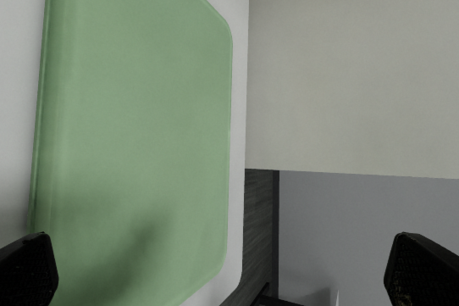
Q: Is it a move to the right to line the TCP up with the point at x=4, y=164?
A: No.
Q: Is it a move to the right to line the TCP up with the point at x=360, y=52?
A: Yes.
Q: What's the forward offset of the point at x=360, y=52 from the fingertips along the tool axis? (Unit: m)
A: The point at x=360, y=52 lies ahead of the gripper tips, along the gripper axis, by 0.38 m.
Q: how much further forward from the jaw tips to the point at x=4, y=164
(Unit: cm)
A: The gripper's remaining advance to be level with the point at x=4, y=164 is 8 cm.
